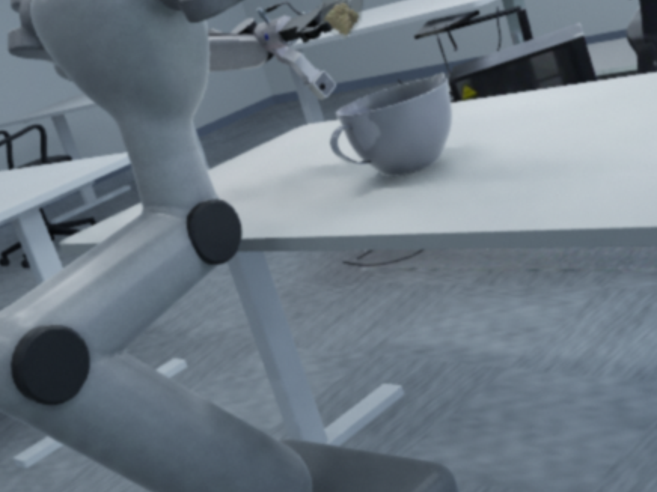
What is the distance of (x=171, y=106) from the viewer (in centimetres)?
154.8

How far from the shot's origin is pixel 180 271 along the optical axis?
5.121ft

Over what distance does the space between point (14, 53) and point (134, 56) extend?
346mm

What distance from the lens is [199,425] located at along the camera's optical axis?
157.3cm

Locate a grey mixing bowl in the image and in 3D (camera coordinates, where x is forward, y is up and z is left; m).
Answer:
[422, 107], at (1.741, 0.235, -0.160)

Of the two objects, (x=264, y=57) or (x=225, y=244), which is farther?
(x=264, y=57)

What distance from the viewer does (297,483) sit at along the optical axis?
1.704 meters

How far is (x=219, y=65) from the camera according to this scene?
2.010m

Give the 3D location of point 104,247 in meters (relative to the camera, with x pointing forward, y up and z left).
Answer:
(1.533, -0.002, 0.338)

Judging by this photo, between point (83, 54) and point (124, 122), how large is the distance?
4.82 inches

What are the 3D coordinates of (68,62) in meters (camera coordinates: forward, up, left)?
(1.547, 0.280, 0.395)

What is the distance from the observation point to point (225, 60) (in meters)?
2.008

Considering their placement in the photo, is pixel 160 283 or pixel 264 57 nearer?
pixel 160 283

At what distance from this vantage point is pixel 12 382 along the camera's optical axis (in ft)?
4.537

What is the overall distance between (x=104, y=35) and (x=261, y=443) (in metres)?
0.697

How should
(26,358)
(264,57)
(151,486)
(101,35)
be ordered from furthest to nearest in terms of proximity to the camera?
(264,57)
(151,486)
(101,35)
(26,358)

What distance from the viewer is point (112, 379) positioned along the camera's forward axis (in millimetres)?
1468

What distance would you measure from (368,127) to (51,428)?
2.384ft
